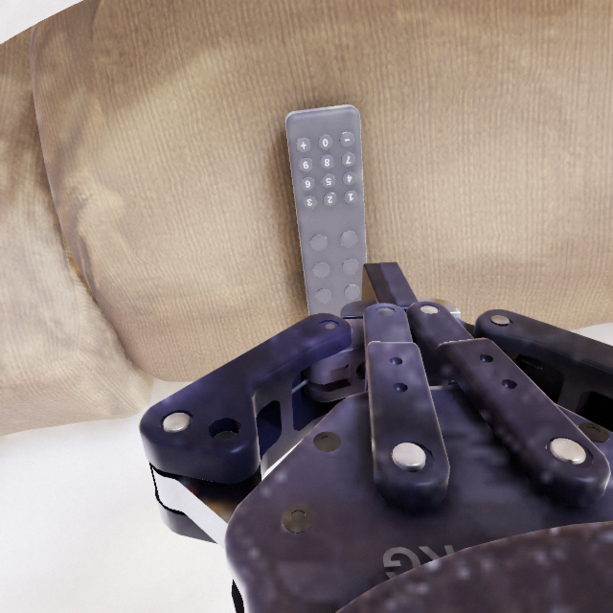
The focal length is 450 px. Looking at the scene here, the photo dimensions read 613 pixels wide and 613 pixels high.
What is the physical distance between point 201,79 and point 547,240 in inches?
10.05

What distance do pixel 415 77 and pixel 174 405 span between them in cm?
26.7

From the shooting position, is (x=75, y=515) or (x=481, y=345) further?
(x=75, y=515)

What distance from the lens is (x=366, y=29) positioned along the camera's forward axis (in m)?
0.27

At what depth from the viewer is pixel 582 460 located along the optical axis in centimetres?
7.1

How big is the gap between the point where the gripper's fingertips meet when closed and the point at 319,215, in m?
0.13

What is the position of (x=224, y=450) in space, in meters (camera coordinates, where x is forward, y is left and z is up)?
(0.080, 0.014, -0.025)

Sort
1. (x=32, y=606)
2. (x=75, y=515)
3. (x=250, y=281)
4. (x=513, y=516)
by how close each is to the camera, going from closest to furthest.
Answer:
1. (x=513, y=516)
2. (x=250, y=281)
3. (x=32, y=606)
4. (x=75, y=515)

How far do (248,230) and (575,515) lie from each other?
0.912ft

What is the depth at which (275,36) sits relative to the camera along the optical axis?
0.27 m

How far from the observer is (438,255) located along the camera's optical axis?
33.4 cm

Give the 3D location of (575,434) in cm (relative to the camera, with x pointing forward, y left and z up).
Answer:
(7.6, -4.5, -2.1)

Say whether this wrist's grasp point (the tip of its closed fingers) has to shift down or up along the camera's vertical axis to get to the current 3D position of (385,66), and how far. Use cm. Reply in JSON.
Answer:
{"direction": "up", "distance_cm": 13.9}

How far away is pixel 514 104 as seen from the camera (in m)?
0.29

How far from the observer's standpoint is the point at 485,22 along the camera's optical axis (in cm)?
27.0

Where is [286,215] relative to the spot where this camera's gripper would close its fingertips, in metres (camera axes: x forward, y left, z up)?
(0.147, 0.041, 0.056)

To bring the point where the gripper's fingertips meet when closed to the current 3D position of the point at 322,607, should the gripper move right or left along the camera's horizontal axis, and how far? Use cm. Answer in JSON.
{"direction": "left", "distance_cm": 2.5}

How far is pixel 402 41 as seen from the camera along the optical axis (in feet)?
0.89

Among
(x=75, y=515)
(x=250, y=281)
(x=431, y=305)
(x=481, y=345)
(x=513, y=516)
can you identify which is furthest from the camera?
(x=75, y=515)

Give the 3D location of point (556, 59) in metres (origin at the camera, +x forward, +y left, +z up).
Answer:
(0.280, -0.154, 0.152)

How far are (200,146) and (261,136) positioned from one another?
0.04 m

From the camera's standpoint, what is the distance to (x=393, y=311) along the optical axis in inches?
4.93

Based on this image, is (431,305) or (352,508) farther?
(431,305)

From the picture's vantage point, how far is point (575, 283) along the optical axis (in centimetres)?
34.0

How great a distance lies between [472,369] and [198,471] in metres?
0.06

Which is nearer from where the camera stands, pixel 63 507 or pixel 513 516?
pixel 513 516

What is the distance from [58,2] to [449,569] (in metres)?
0.26
